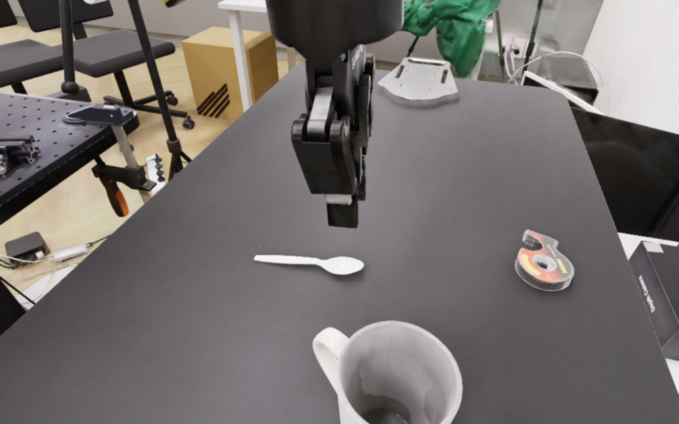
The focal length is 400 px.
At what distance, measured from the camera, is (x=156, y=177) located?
6.315ft

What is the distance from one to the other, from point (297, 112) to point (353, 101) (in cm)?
66.9

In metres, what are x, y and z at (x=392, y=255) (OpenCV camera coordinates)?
(0.072, 0.059, 0.534)

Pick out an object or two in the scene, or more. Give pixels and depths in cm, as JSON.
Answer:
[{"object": "white utensil", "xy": [356, 265], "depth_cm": 50.7}, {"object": "white mug", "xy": [378, 385], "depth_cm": 34.8}, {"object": "metal mounting plate", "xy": [414, 85], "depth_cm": 94.4}, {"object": "black stand", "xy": [165, 112], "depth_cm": 116.7}]

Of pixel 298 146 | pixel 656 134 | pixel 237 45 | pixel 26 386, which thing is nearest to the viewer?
pixel 298 146

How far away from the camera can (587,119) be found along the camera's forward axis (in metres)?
1.197

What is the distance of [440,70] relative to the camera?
1025 millimetres

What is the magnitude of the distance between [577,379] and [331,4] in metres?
0.421

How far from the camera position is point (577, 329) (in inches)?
17.56

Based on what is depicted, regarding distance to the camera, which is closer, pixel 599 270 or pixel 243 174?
pixel 599 270

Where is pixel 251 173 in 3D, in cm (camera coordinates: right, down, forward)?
(-15.2, -6.6, 68.3)

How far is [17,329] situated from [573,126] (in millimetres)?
984

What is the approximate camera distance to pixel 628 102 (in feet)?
5.566

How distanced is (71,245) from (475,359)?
171.4 centimetres

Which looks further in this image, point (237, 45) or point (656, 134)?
point (237, 45)

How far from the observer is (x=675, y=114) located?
4.284 feet

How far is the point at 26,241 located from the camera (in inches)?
61.01

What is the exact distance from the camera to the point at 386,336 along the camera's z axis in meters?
0.309
